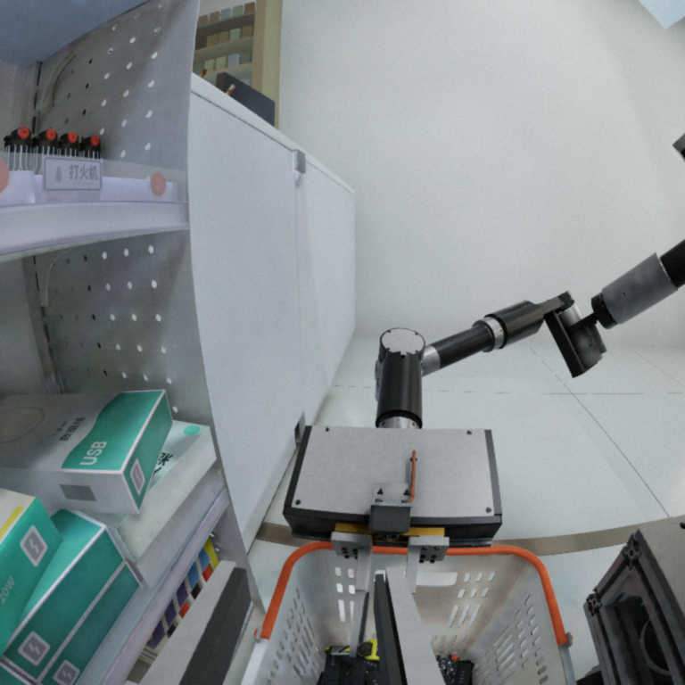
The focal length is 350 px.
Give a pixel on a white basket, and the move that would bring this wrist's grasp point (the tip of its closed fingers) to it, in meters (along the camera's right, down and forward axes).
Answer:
(517, 564), offset (0.242, 0.233, 0.292)

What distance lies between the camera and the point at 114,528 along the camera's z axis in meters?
0.142

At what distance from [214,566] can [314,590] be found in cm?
20.3

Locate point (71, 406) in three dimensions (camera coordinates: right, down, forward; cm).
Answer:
(-19.8, 4.7, 20.3)

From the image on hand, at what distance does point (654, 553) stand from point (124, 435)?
1.386 ft

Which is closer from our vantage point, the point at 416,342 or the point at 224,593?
the point at 224,593

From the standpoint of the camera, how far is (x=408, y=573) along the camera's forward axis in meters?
0.191

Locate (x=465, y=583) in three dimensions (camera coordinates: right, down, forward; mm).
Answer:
(166, 327, 381)

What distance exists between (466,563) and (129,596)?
0.396m

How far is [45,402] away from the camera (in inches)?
8.03

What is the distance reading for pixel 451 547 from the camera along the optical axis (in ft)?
0.725

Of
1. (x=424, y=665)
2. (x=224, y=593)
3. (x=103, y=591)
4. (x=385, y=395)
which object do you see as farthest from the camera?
(x=385, y=395)

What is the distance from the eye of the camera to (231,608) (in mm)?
59

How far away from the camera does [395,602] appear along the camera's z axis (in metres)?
0.061

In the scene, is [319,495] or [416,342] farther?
[416,342]

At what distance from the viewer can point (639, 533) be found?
21.0 centimetres

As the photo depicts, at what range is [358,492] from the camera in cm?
23.4

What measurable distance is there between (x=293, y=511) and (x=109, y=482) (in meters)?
0.127
